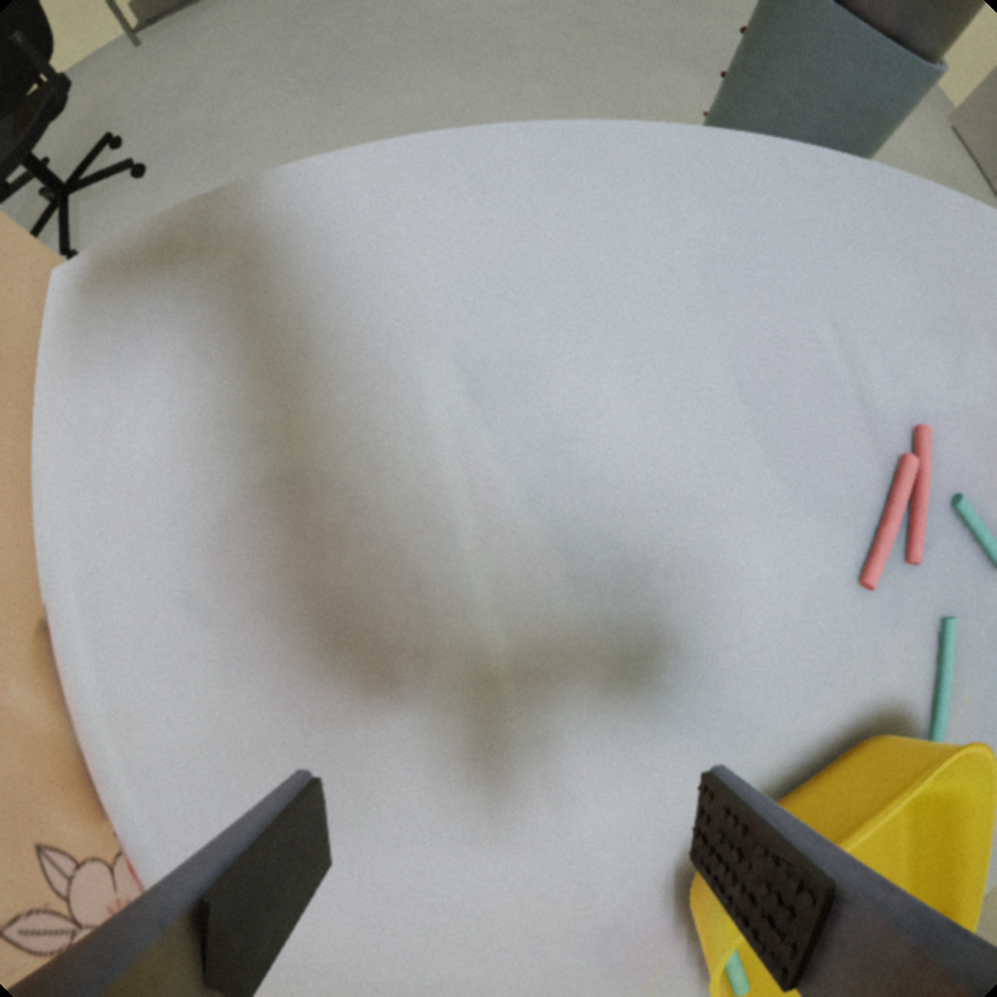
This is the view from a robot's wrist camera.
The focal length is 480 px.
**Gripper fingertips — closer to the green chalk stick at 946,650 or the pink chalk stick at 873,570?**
the pink chalk stick

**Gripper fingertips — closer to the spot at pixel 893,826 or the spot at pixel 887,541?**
the spot at pixel 887,541

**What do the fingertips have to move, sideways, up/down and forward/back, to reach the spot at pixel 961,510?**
right 9.9 in, then up 3.1 in, then forward 3.2 in

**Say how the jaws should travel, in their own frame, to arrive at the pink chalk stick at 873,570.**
right 6.7 in, then up 2.0 in, then forward 3.1 in

